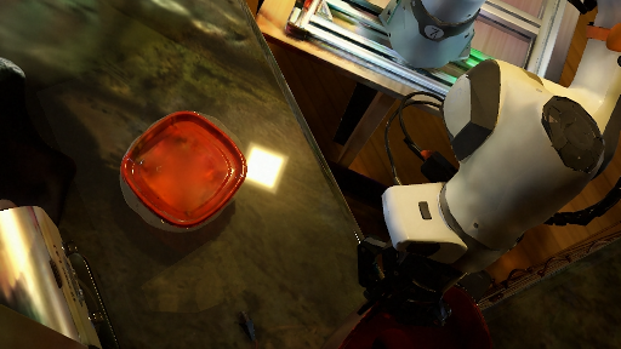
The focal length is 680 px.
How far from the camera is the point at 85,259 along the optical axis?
0.96m

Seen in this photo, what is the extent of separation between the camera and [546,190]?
56.9cm

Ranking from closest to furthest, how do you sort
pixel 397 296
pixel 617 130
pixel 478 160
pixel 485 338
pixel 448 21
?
1. pixel 478 160
2. pixel 617 130
3. pixel 397 296
4. pixel 485 338
5. pixel 448 21

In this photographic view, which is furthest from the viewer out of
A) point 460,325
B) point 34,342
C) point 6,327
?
point 460,325

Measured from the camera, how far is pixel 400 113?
2.502 ft

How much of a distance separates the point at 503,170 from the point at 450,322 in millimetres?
343

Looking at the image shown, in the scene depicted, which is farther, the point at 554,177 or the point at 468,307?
the point at 468,307

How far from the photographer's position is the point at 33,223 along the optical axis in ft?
2.21

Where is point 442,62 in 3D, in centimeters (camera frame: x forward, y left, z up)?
(126.3, -24.6, 21.0)

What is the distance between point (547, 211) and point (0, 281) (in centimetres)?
50.5

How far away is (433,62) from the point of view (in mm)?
1260

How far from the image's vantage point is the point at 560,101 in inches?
22.83

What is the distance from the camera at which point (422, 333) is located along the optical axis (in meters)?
0.86

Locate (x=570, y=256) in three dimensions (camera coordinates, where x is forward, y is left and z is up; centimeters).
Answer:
(145.7, -56.0, -17.6)

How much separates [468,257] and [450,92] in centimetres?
16.4

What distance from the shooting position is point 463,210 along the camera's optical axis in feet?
2.04

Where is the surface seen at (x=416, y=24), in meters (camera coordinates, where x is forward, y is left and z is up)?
(1.187, -0.186, 0.263)

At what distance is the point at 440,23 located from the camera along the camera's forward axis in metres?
1.15

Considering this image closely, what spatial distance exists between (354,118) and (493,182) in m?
1.46

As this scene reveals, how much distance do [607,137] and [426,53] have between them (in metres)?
0.60

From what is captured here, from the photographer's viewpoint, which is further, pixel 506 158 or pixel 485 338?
pixel 485 338

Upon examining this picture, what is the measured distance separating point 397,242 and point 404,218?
2.4 cm

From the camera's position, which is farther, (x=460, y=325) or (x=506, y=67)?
(x=460, y=325)
